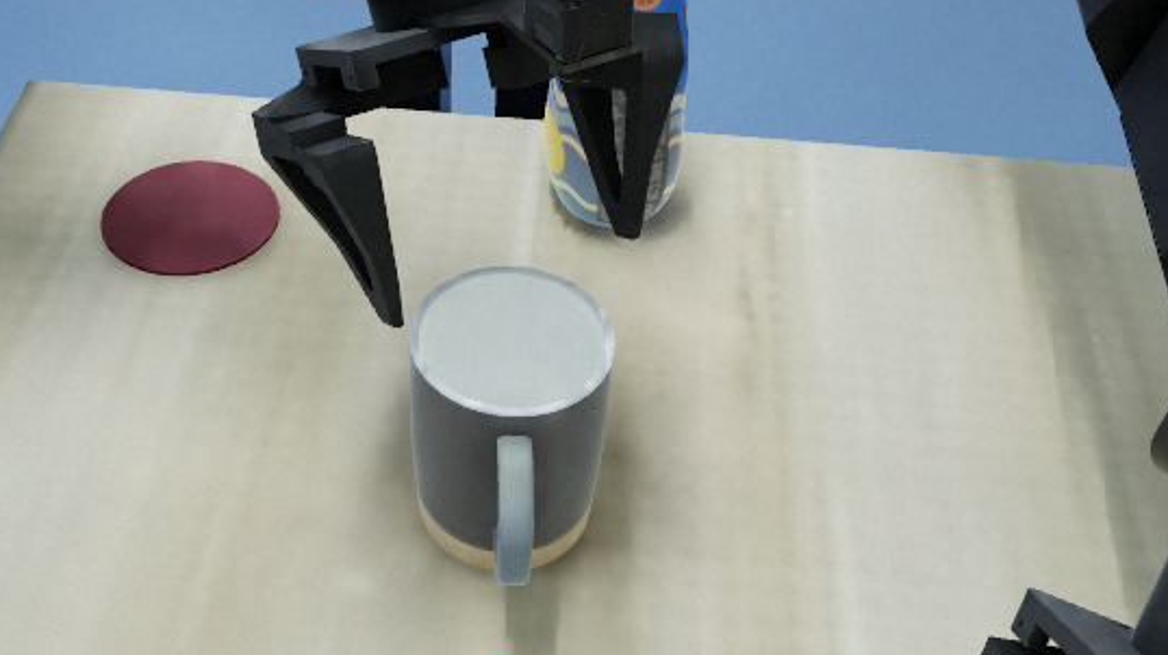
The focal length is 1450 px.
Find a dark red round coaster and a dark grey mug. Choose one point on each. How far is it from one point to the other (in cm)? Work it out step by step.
Dark red round coaster: at (176, 198), depth ≈ 76.7 cm
Dark grey mug: at (502, 367), depth ≈ 62.4 cm
Difference across the image ≈ 19.1 cm
Depth difference = 76.7 - 62.4 = 14.3 cm
Distance = √(difference across the image² + depth difference²) = √(19.1² + 14.3²) = 23.9 cm
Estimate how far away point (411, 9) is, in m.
0.490
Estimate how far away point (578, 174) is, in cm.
73.4
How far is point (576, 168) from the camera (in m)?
0.732
